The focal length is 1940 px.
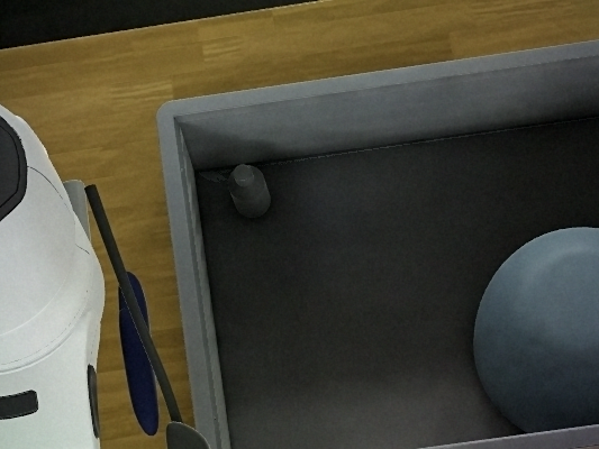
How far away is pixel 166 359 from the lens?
1472 millimetres

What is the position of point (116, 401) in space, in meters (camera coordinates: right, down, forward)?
(-0.138, 0.133, 1.464)

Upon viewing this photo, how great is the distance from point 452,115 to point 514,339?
201 millimetres

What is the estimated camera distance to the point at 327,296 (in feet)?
4.84

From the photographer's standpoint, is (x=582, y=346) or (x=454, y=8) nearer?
(x=582, y=346)

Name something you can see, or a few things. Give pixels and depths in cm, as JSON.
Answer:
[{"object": "small bottle", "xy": [245, 194], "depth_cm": 145.7}]

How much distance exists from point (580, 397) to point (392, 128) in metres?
0.27

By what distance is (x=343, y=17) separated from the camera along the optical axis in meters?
1.57

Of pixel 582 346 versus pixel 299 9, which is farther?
pixel 299 9

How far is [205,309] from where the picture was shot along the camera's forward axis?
1.38 meters

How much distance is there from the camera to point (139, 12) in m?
2.44

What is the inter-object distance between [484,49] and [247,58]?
0.622ft

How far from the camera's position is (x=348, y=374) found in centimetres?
145.2

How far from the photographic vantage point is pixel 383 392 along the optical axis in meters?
1.45

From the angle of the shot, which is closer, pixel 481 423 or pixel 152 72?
pixel 481 423

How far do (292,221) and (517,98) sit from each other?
19.7 centimetres

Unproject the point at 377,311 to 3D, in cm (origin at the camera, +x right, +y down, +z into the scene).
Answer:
(5.9, 6.6, 146.9)

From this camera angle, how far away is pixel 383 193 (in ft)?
4.93
